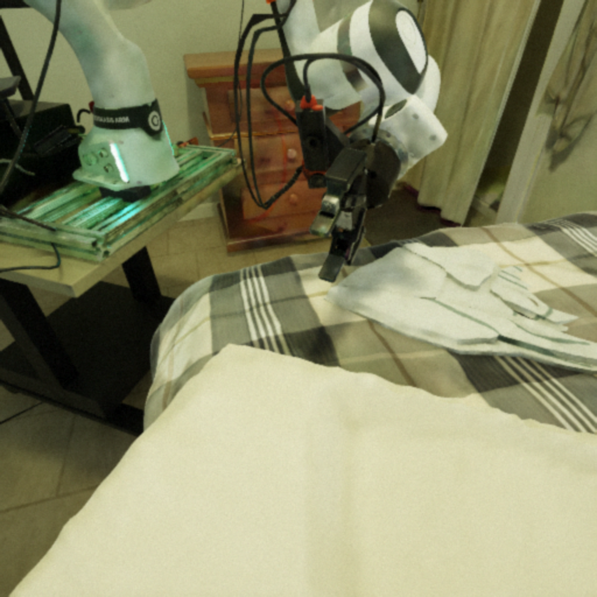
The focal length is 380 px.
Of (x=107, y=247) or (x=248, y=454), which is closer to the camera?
(x=248, y=454)

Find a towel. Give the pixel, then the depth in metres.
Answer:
(433,286), 0.584 metres

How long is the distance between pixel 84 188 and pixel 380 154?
0.670 metres

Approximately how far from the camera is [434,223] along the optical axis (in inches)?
86.77

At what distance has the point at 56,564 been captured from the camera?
0.244 meters

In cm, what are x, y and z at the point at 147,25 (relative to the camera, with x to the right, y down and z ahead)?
(-70.4, -127.4, 177.7)

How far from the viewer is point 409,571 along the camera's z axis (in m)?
0.270

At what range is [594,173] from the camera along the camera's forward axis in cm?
144.9

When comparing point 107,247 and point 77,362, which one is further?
point 77,362

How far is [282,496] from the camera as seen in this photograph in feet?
0.933

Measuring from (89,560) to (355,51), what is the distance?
21.36 inches

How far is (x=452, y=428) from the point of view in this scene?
35.0 centimetres

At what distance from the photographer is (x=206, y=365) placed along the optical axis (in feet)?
1.343

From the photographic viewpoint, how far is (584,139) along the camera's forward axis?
1.460m

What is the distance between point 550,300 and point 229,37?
6.500 ft

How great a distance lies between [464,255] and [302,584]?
54.8cm

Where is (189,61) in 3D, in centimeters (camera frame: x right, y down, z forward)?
(-46.3, -100.8, 162.0)

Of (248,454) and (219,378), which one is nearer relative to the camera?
(248,454)
